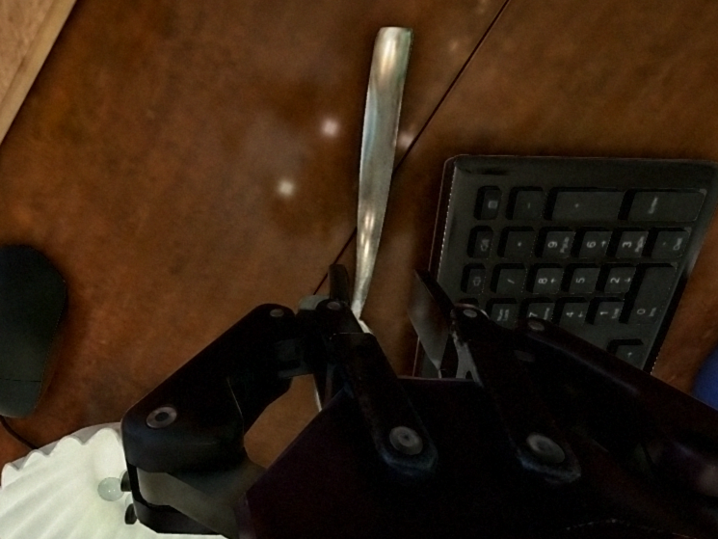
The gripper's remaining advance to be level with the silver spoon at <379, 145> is 3 centimetres.
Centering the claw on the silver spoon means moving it 0 centimetres to the right and 6 centimetres up.
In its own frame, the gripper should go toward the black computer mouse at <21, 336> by 18 centimetres to the left and 4 centimetres down.
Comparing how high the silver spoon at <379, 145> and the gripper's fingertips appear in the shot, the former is higher.
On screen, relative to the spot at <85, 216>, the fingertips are lower.
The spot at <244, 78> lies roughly 11 centimetres from the fingertips.
